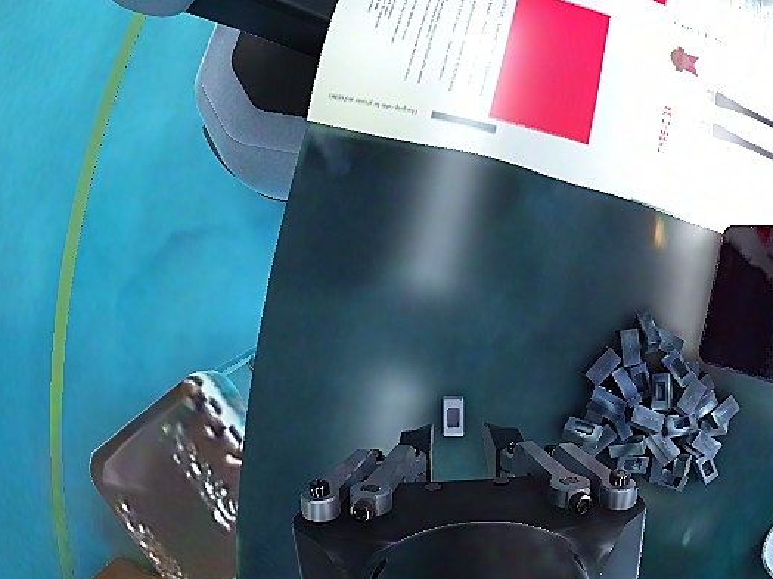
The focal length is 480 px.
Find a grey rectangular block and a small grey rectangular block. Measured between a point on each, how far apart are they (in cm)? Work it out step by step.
Grey rectangular block: at (609, 361), depth ≈ 24.4 cm
Small grey rectangular block: at (452, 417), depth ≈ 25.0 cm
Gap across the image ≈ 8.8 cm
Depth gap = 25.0 - 24.4 = 0.6 cm
Distance = √(gap across the image² + depth gap²) = √(8.8² + 0.6²) = 8.8 cm
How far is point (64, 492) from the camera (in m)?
1.014
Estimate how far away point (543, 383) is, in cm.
25.2
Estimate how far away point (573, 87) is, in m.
0.244
